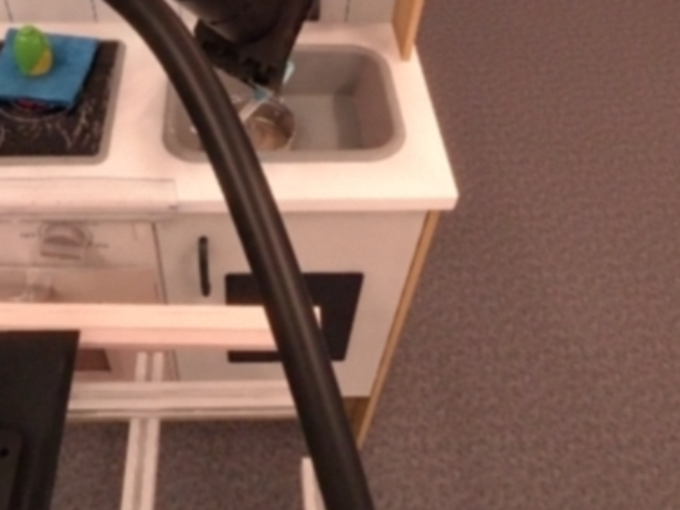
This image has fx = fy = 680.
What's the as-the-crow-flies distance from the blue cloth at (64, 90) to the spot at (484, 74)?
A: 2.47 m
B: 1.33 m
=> B
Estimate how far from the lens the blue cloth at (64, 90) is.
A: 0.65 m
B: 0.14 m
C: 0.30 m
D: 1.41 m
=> A
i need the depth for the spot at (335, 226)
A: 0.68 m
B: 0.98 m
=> A
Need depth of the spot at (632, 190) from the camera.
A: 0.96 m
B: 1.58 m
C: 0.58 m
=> B
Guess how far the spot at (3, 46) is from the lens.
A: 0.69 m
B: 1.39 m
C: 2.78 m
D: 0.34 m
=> A
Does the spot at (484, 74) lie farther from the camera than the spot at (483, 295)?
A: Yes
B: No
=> A
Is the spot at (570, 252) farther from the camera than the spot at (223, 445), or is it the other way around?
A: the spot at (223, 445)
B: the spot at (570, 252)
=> B
